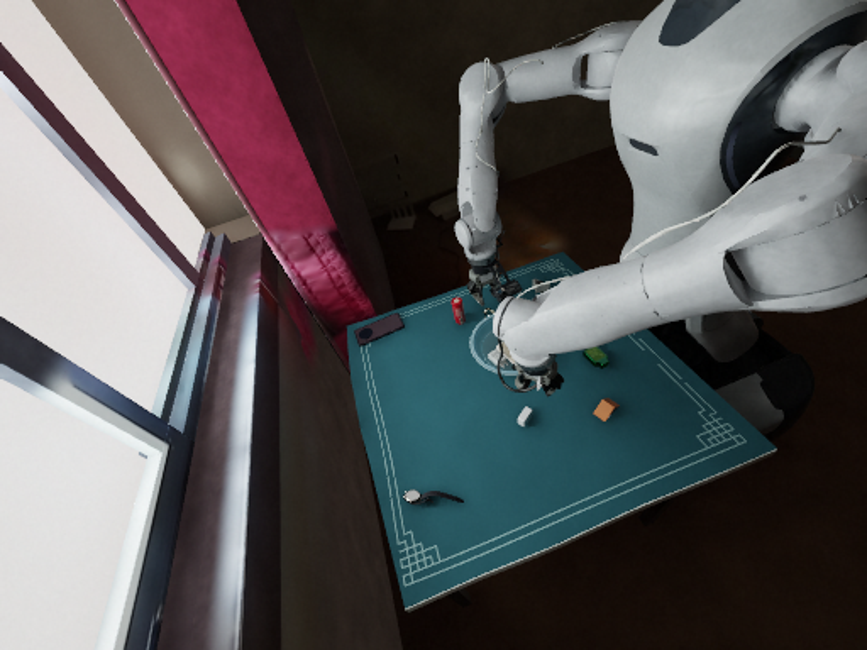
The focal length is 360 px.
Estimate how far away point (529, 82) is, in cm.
79.2
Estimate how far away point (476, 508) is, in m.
0.750
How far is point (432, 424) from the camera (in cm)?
89.8
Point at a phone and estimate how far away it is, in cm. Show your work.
Location: (390, 327)
Edges: (357, 338), (401, 319)
Size in the image = sqrt((401 - 357)**2 + (338 - 319)**2) = 48 px
Actual size ~ 15.4 cm
Distance = focal length * actual size / size in the image = 360 * 15.4 / 48 = 115.5 cm
